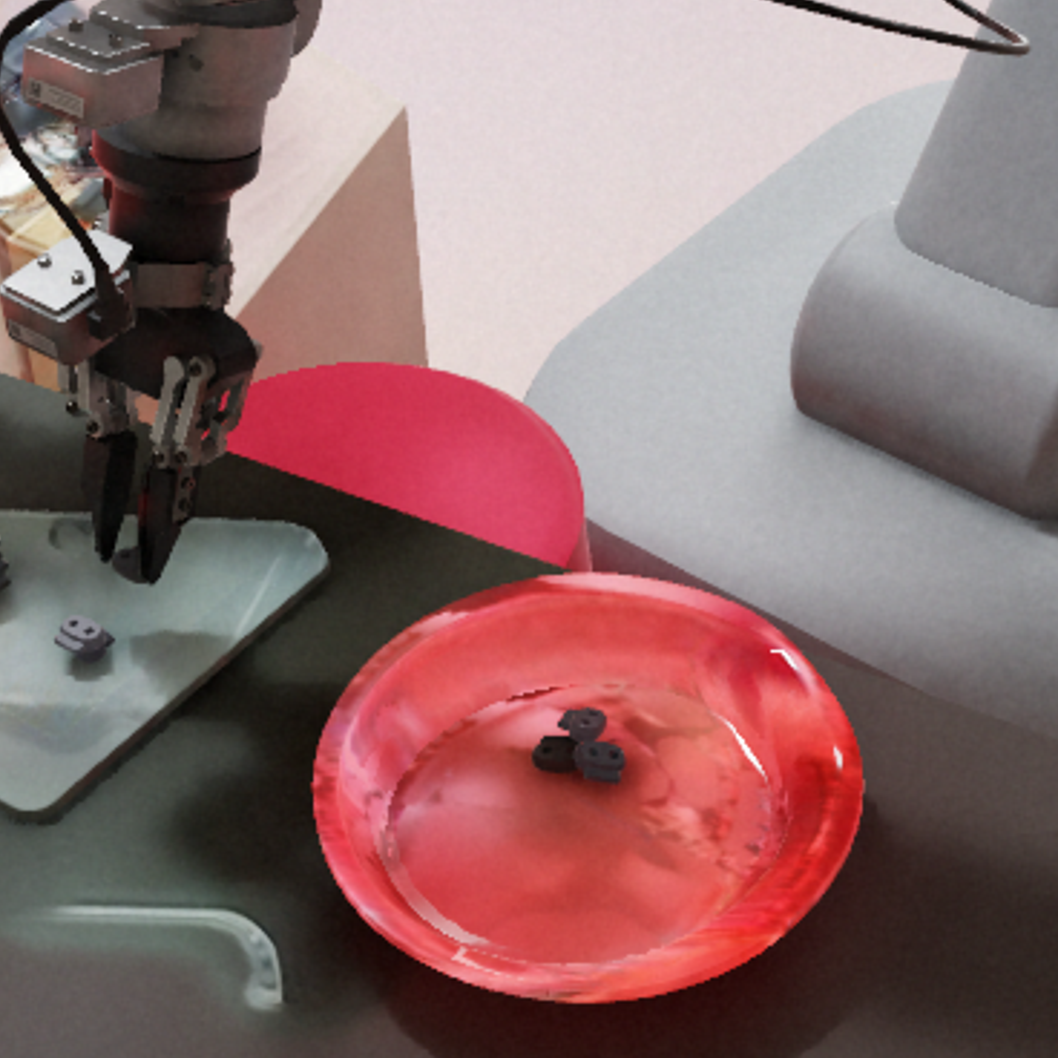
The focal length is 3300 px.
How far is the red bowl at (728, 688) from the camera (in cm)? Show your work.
Physical size ≈ 21.8 cm
Edges: (314, 787), (861, 787)
Size in the image = 861 - 314 = 547 px
Distance = focal length · physical size / size in the image = 3300 · 21.8 / 547 = 131.5 cm
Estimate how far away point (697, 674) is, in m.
1.389
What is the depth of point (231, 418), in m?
1.391
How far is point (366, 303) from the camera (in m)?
2.131
